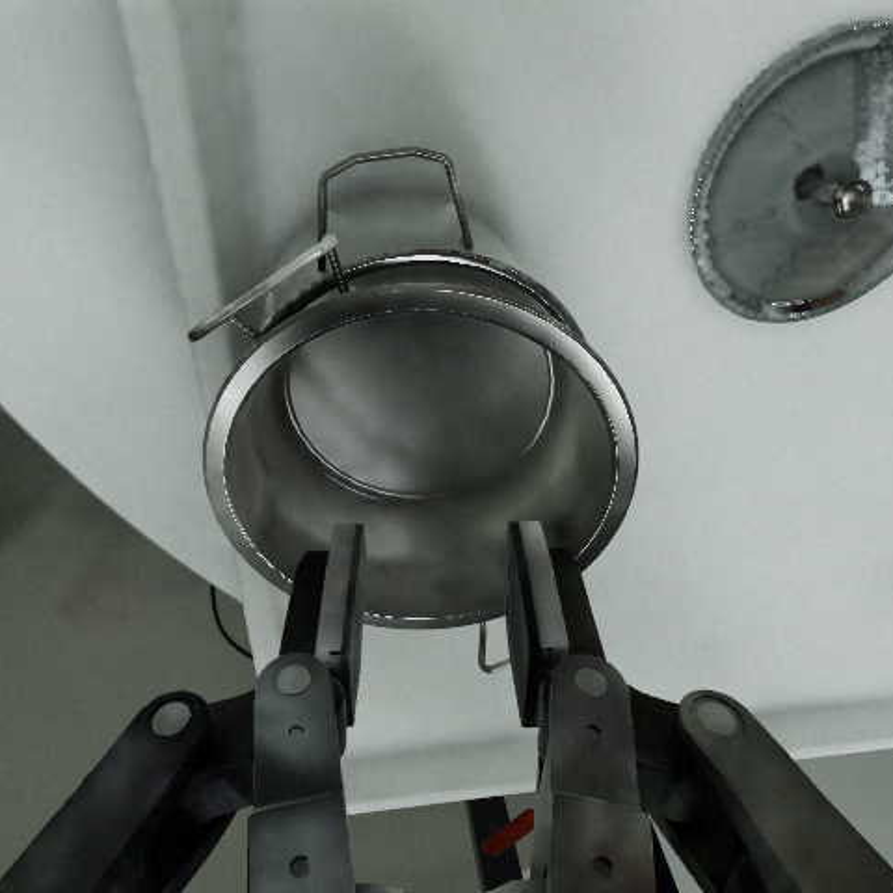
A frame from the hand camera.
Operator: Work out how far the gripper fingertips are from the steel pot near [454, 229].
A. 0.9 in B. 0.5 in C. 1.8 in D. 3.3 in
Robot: D
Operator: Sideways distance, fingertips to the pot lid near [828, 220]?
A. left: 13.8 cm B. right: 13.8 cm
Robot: B
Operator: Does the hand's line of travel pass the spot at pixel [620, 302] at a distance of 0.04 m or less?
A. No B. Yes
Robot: A
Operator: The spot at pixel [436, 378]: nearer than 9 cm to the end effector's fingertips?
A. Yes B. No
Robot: A
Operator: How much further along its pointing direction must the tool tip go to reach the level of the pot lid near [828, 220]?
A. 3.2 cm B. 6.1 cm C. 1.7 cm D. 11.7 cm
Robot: D
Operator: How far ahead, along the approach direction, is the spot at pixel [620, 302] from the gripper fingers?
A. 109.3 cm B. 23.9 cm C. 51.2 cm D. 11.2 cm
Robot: D
